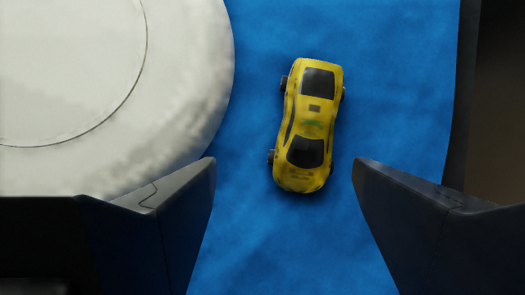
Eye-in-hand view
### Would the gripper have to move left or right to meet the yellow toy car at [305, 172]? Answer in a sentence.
Pretty sure it's right.

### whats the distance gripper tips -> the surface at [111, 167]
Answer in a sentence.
That's about 87 millimeters.

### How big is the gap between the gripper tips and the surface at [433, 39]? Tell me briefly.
Estimated at 145 millimeters.

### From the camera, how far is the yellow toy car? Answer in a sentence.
That's 157 millimeters.

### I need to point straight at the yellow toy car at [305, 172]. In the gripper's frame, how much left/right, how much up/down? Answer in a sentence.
It's 15 millimeters right and 20 millimeters down.

